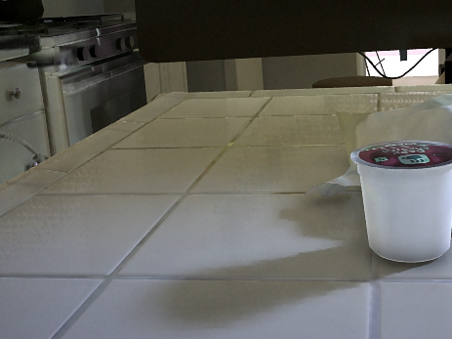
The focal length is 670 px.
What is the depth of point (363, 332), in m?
0.23
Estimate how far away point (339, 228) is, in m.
0.33
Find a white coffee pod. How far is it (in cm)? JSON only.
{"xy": [398, 229], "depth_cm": 27.6}
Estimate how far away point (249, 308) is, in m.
0.25
